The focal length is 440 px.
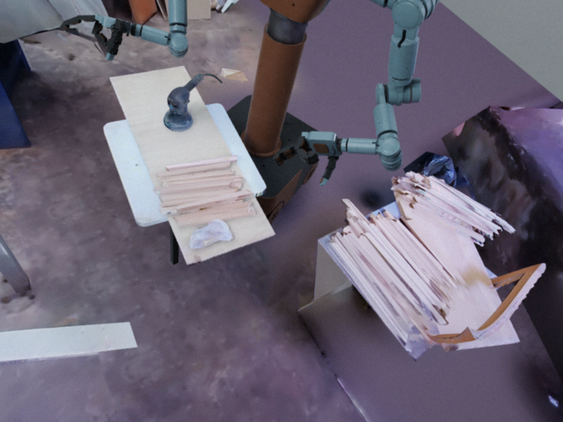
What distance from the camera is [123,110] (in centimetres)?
180.3

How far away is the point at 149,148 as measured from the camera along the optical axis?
1.719 meters

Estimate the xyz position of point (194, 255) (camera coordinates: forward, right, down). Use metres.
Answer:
(1.500, -0.292, 0.149)

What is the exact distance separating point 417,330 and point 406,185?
0.588 meters

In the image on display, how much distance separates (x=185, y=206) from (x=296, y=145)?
0.458m

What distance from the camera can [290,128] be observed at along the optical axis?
2157 mm

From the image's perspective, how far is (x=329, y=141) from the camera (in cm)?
137.1

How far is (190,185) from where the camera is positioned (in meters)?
1.619

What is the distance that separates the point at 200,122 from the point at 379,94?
768 mm

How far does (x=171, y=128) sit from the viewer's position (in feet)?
5.868

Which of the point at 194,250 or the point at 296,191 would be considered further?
the point at 296,191

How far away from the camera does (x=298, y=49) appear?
1.592m

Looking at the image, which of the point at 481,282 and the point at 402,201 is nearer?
the point at 481,282

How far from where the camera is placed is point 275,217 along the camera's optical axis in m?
2.129

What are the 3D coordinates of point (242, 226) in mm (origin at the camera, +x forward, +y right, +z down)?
(1602, -142, 55)

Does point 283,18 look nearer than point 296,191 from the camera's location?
Yes

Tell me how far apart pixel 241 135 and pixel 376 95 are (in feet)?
2.512

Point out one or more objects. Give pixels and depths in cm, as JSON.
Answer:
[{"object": "power sander", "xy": [175, 103], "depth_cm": 168.9}, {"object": "wooden strip", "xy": [382, 246], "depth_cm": 154.3}, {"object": "box", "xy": [329, 268], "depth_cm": 171.0}]
